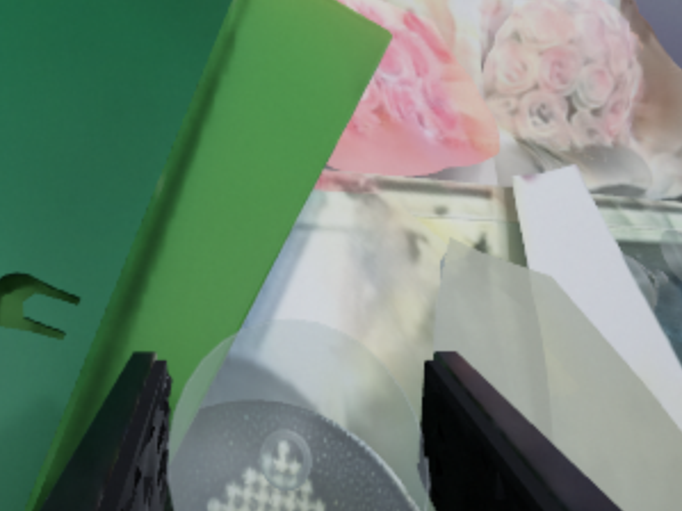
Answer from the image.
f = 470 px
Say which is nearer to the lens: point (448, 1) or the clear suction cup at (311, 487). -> the clear suction cup at (311, 487)
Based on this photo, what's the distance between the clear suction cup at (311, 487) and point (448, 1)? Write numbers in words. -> sixty-one centimetres
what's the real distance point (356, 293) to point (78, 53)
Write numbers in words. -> eighteen centimetres
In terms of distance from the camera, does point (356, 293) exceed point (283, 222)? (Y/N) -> Y
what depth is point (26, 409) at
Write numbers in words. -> eight centimetres
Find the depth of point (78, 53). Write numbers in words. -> eleven centimetres
